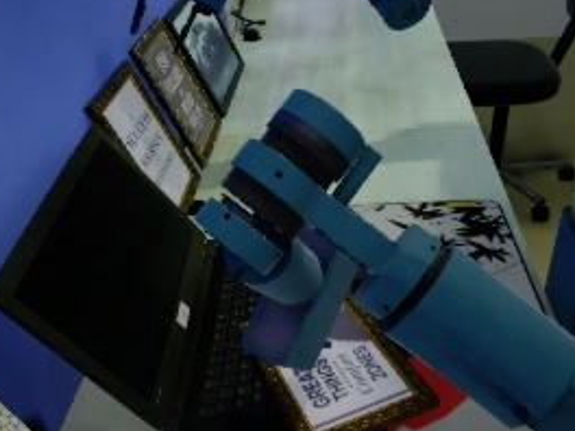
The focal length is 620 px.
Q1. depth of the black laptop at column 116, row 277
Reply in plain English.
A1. It's 693 mm away.

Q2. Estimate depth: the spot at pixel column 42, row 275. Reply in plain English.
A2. That's 600 mm.

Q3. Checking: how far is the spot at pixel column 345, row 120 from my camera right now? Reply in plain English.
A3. Looks like 357 mm.

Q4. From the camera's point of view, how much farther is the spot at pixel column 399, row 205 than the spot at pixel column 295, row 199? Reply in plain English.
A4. It's 666 mm deeper.

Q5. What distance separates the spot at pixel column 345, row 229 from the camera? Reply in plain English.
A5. I'd estimate 357 mm.

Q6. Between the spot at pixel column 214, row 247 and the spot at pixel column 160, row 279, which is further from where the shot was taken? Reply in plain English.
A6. The spot at pixel column 214, row 247 is the more distant one.

